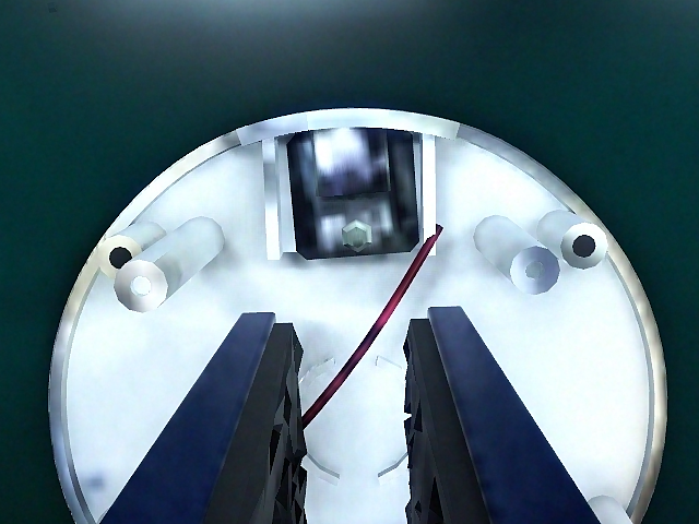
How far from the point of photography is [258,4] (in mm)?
107

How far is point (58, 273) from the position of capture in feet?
0.373

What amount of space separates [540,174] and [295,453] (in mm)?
49

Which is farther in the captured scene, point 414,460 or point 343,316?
point 343,316

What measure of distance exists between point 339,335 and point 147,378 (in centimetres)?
2.7

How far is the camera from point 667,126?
4.32 inches

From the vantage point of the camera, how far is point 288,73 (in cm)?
10.9

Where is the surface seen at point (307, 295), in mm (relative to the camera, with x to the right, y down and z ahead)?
(-6, 4, 111)

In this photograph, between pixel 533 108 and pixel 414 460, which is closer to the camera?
pixel 414 460

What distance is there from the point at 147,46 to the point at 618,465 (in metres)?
0.086

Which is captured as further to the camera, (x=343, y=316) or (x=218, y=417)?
(x=343, y=316)

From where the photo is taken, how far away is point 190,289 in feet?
0.365

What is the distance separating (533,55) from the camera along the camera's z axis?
0.355ft

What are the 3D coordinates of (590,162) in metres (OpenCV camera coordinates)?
(0.032, -0.013, 0.111)

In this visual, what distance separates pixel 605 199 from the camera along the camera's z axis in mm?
111

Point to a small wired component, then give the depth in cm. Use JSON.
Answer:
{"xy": [339, 169], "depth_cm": 9.5}

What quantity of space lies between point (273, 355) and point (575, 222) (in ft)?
0.139

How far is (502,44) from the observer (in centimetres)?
10.8
